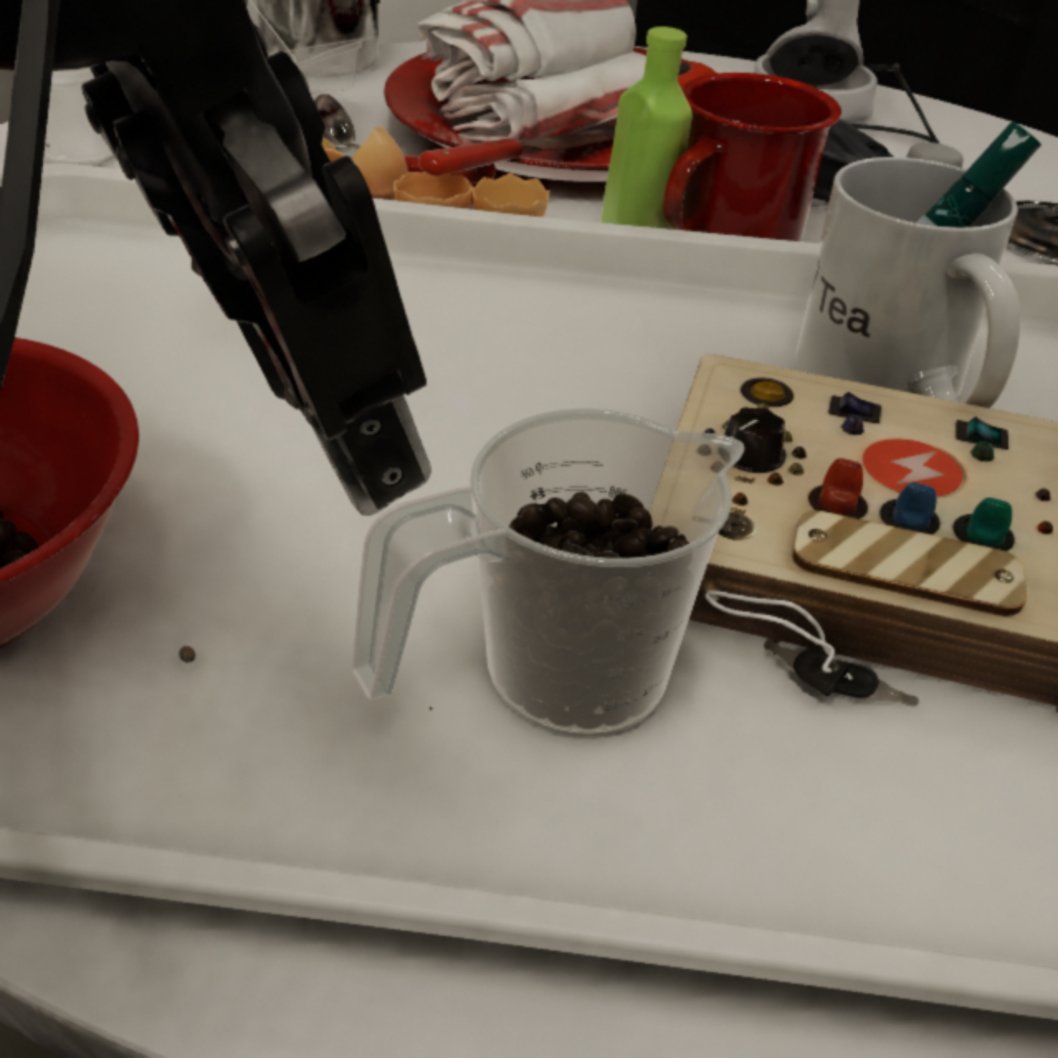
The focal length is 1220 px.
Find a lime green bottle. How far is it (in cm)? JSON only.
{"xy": [640, 142], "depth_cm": 67.1}
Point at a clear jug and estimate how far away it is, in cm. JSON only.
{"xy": [599, 638], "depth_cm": 37.9}
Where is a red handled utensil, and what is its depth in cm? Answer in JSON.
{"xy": [453, 162], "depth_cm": 69.4}
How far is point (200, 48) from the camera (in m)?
0.212
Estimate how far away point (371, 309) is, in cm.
22.9
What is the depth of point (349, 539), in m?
0.489
